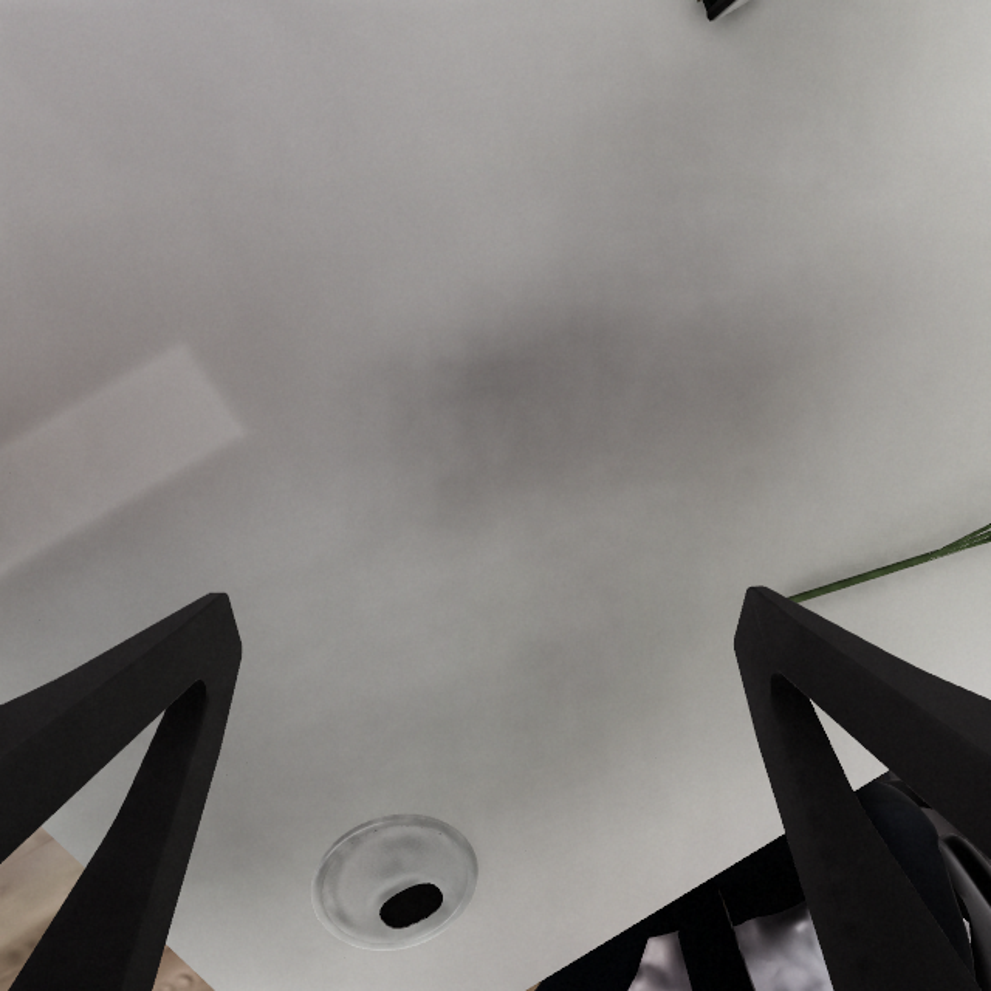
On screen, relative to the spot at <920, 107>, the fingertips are lower.
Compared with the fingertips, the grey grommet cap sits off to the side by 0.041 meters to the left.
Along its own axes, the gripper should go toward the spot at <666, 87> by 0.059 meters to the right and 0.080 meters up.
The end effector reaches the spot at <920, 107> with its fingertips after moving 0.152 meters to the right, 0.074 meters up and 0.176 meters forward.
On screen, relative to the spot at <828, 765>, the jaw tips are higher.
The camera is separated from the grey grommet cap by 0.272 meters.
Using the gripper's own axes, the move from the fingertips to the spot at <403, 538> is 0.030 meters to the left, 0.058 meters down and 0.106 meters forward.
